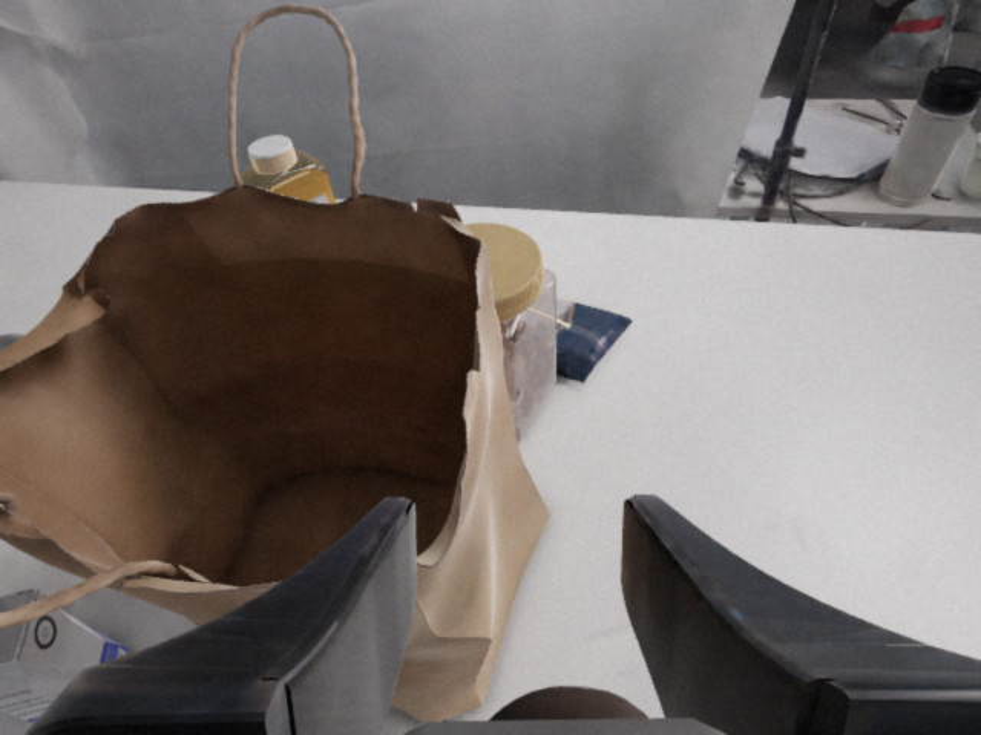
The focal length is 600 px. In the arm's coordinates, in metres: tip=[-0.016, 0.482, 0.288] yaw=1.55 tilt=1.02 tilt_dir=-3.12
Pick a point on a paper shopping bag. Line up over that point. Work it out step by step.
Paper shopping bag: at (324, 320)
Where the gripper would land: below the image
Offset right in the image: about -0.126 m
Offset up in the image: about 0.220 m
Image right, in the arm's axes = (cos(yaw), sin(yaw)) = (cos(1.55), sin(1.55)) = (0.021, 1.000)
Image up, in the arm's axes = (-sin(yaw), cos(yaw)) = (-1.000, 0.021)
Move = offset right * image right + offset up * image up = -0.126 * (0.021, 1.000) + 0.220 * (-1.000, 0.021) = (-0.223, -0.121) m
Goal = tip + move = (-0.016, 0.482) + (-0.223, -0.121) = (-0.239, 0.361) m
Length of the move = sqrt((-0.223)^2 + (-0.121)^2) = 0.254 m
Lined up before the move (within 0.02 m)? 0.254 >= 0.02, so no
